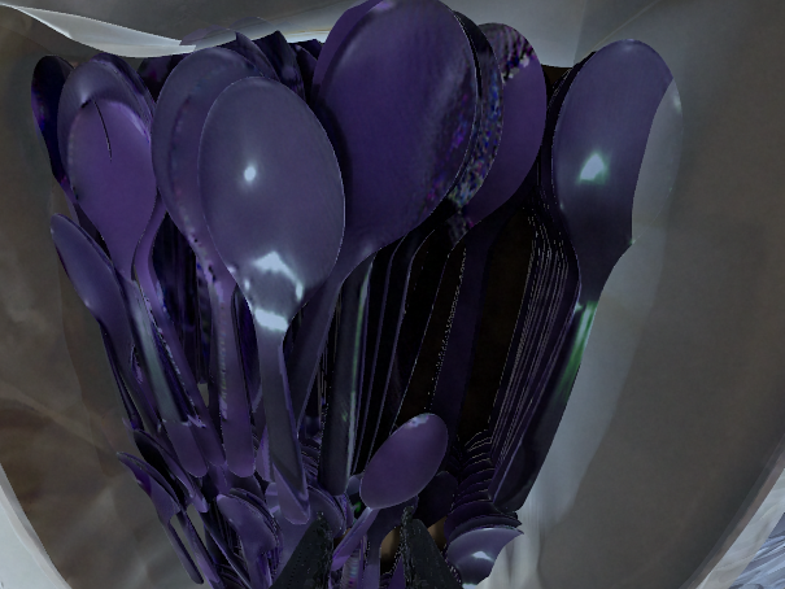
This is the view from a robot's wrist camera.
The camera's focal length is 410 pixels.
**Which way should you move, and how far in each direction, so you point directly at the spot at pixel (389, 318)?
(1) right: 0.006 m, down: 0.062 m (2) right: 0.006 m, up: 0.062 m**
(2) right: 0.006 m, up: 0.062 m

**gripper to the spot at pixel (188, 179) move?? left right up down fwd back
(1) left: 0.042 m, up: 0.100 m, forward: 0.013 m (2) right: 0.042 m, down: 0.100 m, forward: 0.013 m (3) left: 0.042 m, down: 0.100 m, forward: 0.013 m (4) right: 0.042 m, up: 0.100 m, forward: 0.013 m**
(1) left: 0.042 m, up: 0.100 m, forward: 0.013 m

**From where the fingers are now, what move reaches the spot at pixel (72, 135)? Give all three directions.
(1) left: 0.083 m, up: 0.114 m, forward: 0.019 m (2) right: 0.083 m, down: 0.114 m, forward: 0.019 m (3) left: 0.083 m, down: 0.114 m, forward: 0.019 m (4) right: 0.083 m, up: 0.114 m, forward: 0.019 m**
(1) left: 0.083 m, up: 0.114 m, forward: 0.019 m

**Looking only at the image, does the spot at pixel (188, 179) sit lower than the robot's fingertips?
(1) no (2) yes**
(1) no

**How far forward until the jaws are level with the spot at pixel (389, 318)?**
0.022 m.

